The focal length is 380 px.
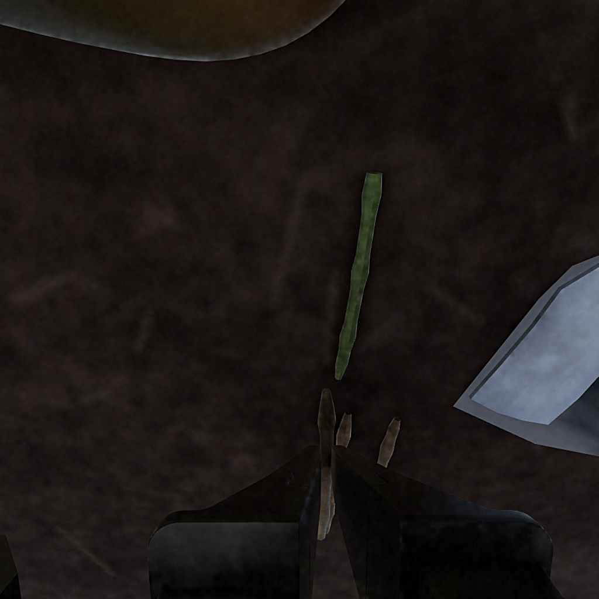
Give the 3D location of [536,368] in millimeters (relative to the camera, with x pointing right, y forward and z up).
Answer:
(100, 161, -29)

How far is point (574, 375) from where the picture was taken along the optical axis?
0.535 feet

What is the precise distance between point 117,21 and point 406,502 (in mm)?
104

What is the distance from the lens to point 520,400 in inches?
6.65

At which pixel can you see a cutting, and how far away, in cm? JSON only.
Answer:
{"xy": [390, 434], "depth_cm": 17.5}

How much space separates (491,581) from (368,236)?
0.098m

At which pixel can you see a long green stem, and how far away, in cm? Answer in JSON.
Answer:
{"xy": [355, 295], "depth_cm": 14.4}

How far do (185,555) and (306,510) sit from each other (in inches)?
1.04

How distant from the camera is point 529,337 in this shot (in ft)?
0.506

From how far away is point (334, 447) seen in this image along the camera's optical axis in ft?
0.451

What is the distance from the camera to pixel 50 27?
6.7 cm

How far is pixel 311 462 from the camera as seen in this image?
0.378 feet

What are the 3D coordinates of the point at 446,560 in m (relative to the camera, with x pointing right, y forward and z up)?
(0.028, 0.073, -0.050)

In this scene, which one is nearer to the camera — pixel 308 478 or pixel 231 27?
pixel 231 27

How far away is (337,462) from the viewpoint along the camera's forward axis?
12.5 cm

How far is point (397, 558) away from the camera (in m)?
0.075

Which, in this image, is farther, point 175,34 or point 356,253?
point 356,253

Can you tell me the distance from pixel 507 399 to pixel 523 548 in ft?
0.355

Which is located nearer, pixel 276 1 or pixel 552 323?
pixel 276 1
